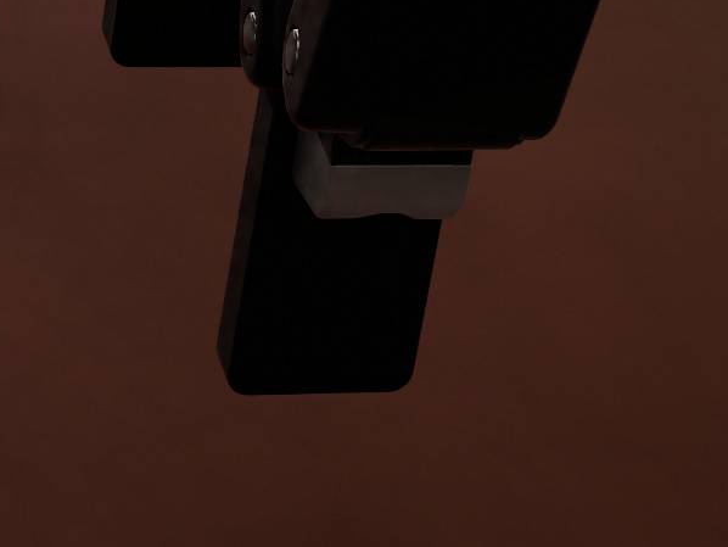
**Question:** I want to know how far point (11,311) is from the camera.
**Answer:** 1.31 meters

**Question:** I want to know how far point (95,436) is from the camera.
**Answer:** 1.26 meters

**Question:** I want to know how far point (558,274) is from the camera.
**Answer:** 1.40 meters

**Question:** I want to know how far point (559,240) is from the camera.
**Answer:** 1.42 meters

**Question:** I want to know how far point (571,417) is from the camera.
**Answer:** 1.32 meters

**Question:** I want to know how far point (595,84) is from the camera.
**Answer:** 1.53 meters

**Question:** Please report the distance between the lens and point (77,507).
**Answer:** 1.22 meters

**Question:** Using depth, how far is point (559,240) from point (95,436)?
**Answer:** 0.24 meters

